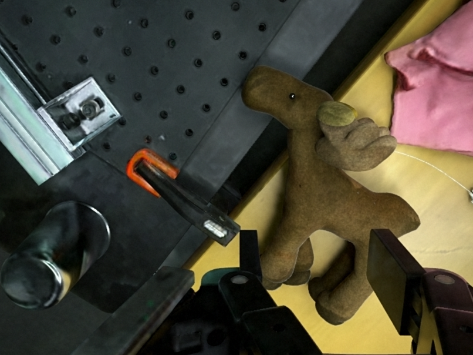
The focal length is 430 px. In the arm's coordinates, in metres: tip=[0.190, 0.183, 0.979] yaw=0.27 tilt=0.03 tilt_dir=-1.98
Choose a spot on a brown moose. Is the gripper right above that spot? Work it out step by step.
Brown moose: at (334, 133)
Spot straight below the gripper: (256, 75)
Offset right in the picture ≈ 0.037 m
Offset up in the picture ≈ 0.016 m (measured in the arm's xy plane; from this camera angle, the point appears below the landing spot)
Picture right, in the arm's axes = (cos(yaw), sin(yaw)) = (cos(0.27), sin(0.27)) = (0.964, 0.267)
Picture up, in the arm's axes = (-sin(yaw), cos(yaw)) = (-0.267, 0.964)
Move = offset right × picture right + offset up × picture up = 0.037 × (0.964, 0.267) + 0.016 × (-0.267, 0.964) = (0.031, 0.025) m
Target = tip + move = (0.190, 0.183) + (0.031, 0.025) = (0.221, 0.208) m
Length of the move = √(0.031² + 0.025²) = 0.040 m
Lined up (within 0.02 m)? 0.040 ≥ 0.02, so no
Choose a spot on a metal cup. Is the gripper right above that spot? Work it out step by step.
Metal cup: at (56, 253)
Spot straight below the gripper: (256, 75)
Offset right in the picture ≈ -0.170 m
Offset up in the picture ≈ -0.071 m
Picture right, in the arm's axes = (cos(yaw), sin(yaw)) = (cos(0.27), sin(0.27)) = (0.964, 0.267)
Picture up, in the arm's axes = (-sin(yaw), cos(yaw)) = (-0.267, 0.964)
Move = offset right × picture right + offset up × picture up = -0.170 × (0.964, 0.267) + (-0.071) × (-0.267, 0.964) = (-0.145, -0.114) m
Target = tip + move = (0.190, 0.183) + (-0.145, -0.114) = (0.045, 0.069) m
Length of the move = √((-0.145)² + (-0.114)²) = 0.184 m
Lined up (within 0.02 m)? 0.184 ≥ 0.02, so no
